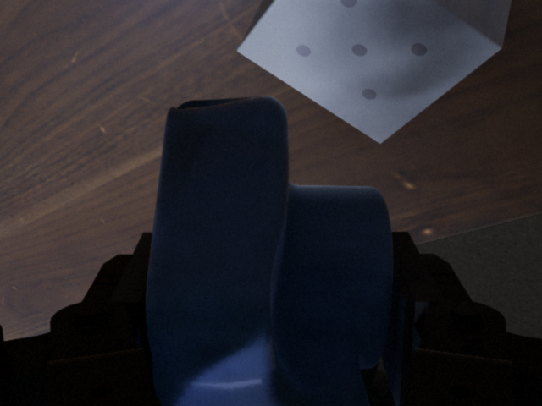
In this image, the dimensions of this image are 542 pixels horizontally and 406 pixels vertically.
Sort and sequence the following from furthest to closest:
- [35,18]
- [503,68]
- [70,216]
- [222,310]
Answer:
1. [70,216]
2. [35,18]
3. [503,68]
4. [222,310]

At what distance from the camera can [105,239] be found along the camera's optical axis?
0.451 meters

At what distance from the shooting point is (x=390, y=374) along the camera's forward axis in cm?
13.6

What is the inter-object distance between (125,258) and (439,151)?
18.1 centimetres

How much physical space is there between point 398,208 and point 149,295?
24.1cm

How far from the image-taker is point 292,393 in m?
0.118

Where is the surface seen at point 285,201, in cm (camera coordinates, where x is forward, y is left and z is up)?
(11.9, -0.2, 0.0)

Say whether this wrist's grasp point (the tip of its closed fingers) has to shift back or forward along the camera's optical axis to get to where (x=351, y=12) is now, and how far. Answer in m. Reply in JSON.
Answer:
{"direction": "forward", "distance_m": 0.035}

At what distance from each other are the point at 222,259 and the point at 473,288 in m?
1.925

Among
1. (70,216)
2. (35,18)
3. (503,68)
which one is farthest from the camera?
(70,216)

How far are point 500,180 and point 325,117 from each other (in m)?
0.076

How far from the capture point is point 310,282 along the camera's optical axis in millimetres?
129

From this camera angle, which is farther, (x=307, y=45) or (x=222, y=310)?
(x=307, y=45)

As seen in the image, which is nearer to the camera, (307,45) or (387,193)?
(307,45)

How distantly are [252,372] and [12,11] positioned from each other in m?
0.248

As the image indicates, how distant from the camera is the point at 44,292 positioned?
55.0 centimetres

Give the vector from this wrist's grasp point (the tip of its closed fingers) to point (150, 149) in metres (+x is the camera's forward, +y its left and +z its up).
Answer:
(0.205, 0.060, 0.044)

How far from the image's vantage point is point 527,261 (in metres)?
1.783

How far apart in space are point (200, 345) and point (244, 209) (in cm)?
2.2

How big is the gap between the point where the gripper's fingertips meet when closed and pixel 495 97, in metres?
0.149

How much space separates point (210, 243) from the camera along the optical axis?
0.367 feet

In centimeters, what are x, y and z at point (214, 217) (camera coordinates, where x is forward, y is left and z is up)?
(11.4, 0.9, -0.2)

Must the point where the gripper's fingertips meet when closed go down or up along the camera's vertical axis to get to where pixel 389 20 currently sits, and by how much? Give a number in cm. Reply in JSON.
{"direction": "up", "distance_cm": 6.4}

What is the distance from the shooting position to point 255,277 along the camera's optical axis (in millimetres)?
110

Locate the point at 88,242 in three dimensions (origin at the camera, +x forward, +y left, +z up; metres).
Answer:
(0.461, 0.116, -0.025)

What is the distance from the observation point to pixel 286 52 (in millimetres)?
208

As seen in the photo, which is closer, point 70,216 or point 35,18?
point 35,18
